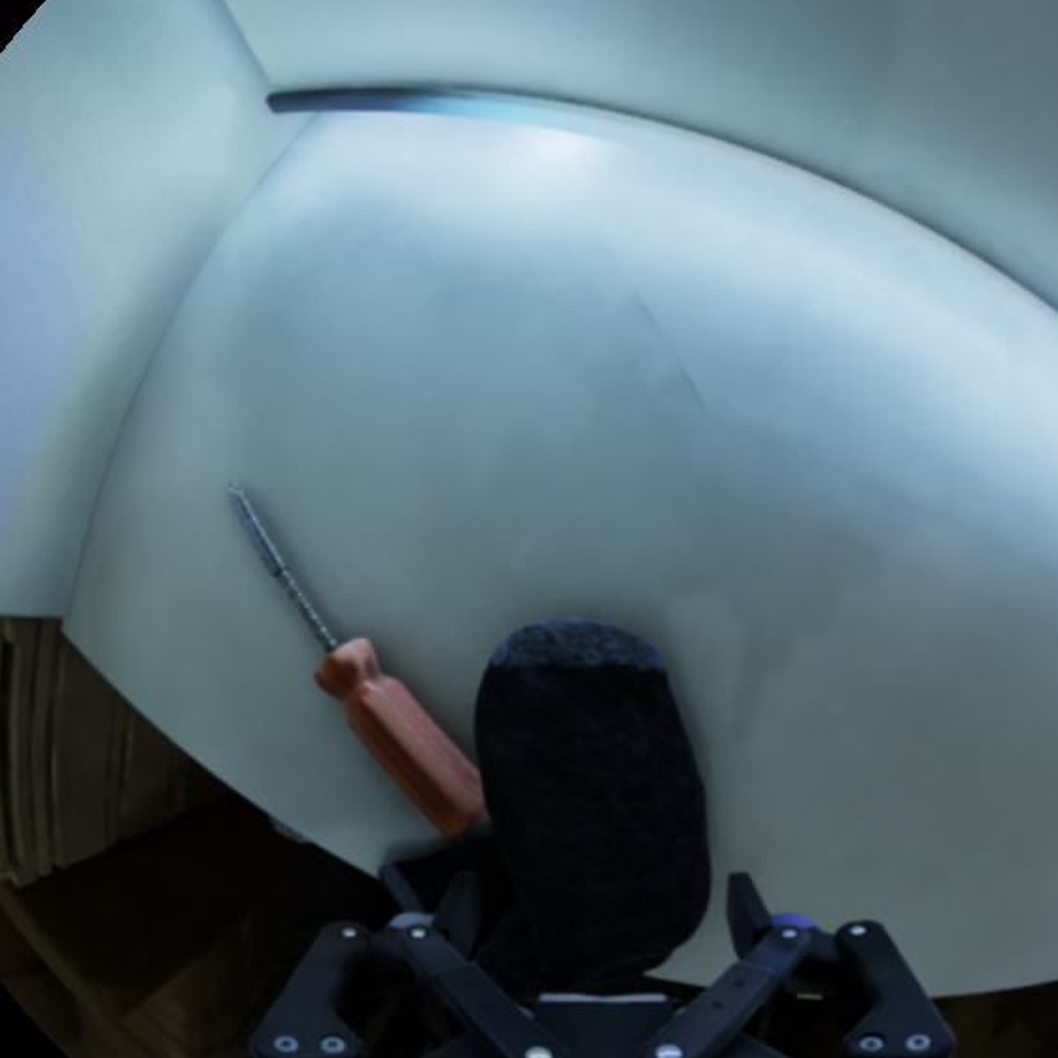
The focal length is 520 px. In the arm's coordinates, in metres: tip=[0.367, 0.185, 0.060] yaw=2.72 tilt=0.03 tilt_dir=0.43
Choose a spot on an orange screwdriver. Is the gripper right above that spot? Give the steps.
Orange screwdriver: pixel (382, 715)
Where the gripper would land: (603, 857)
Gap right in the picture ≈ -0.085 m
Gap up in the picture ≈ 0.060 m
Picture right, in the arm's axes = (cos(yaw), sin(yaw)) = (cos(2.72), sin(2.72)) = (-0.912, 0.409)
Picture up, in the arm's axes = (-sin(yaw), cos(yaw)) = (-0.409, -0.912)
Move = gap right × picture right + gap up × picture up = -0.085 × (-0.912, 0.409) + 0.060 × (-0.409, -0.912) = (0.053, -0.089) m
Goal = tip + move = (0.367, 0.185) + (0.053, -0.089) = (0.420, 0.096) m
Distance to move = √(0.053² + (-0.089)²) = 0.104 m
Lined up (within 0.02 m)? 0.104 ≥ 0.02, so no
